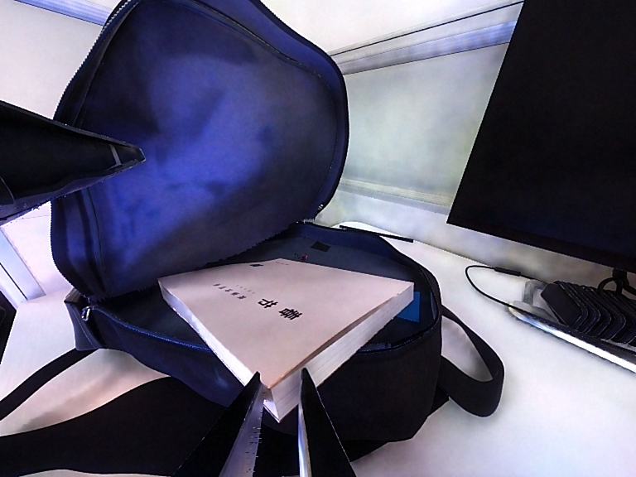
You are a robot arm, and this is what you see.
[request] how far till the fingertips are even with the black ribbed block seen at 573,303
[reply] About 13.6 cm.
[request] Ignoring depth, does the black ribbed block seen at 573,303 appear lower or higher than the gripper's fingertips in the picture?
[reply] Higher.
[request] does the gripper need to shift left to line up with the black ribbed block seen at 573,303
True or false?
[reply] False.
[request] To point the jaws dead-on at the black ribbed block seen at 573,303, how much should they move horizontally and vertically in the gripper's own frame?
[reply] Right by 32.9 cm; down by 5.2 cm.
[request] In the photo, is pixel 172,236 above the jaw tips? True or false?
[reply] True.
